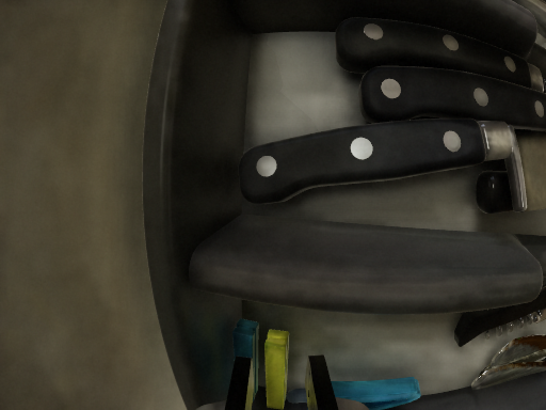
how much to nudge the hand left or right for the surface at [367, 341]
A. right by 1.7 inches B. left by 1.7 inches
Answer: A
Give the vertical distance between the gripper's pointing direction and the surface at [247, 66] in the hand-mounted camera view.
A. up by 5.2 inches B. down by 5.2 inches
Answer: A
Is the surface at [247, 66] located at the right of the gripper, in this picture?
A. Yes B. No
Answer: B
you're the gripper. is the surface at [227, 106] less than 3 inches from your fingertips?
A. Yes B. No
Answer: B
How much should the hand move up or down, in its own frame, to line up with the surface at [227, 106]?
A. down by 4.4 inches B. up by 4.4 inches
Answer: B
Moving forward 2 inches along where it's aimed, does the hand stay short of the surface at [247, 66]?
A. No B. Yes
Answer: A
